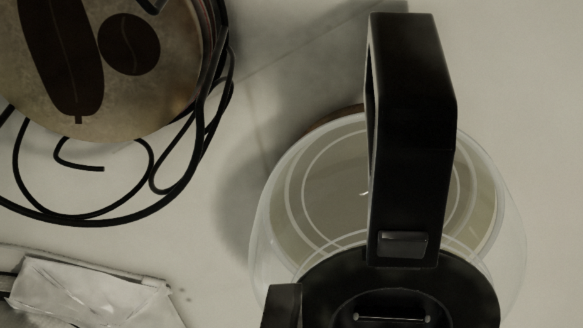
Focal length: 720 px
<question>Quick one: is the small plastic bag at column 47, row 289 leftward of the tool tip?
[a] No
[b] Yes</question>
<answer>[b] Yes</answer>
<question>The small plastic bag: how far in front of the fingers, along the direction the hand points?
[a] 0.229 meters
[b] 0.421 meters
[c] 1.427 meters
[d] 0.775 meters</question>
<answer>[a] 0.229 meters</answer>
<question>gripper pushed 0.05 meters where it points... still short of the glass coffee pot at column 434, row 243?
[a] Yes
[b] No</question>
<answer>[a] Yes</answer>
<question>Find the gripper displacement, left-right and up-down in the camera view, that aligns it with point column 312, row 105.
[a] 0.037 meters to the left; 0.019 meters up
[b] 0.037 meters to the right; 0.019 meters up</question>
<answer>[a] 0.037 meters to the left; 0.019 meters up</answer>
